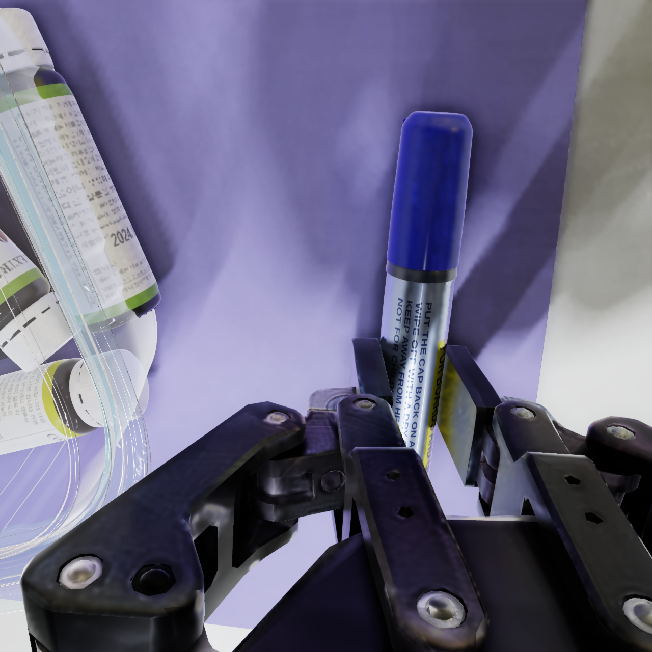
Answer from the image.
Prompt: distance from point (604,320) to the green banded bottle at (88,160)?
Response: Roughly 143 mm

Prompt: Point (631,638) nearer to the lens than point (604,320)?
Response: Yep

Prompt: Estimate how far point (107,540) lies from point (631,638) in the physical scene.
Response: Roughly 68 mm

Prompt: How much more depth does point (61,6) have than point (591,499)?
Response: Roughly 60 mm

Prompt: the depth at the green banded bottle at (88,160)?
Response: Roughly 151 mm

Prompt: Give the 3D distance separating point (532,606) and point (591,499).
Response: Roughly 22 mm

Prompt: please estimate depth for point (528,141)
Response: Roughly 153 mm

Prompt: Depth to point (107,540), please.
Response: Roughly 86 mm

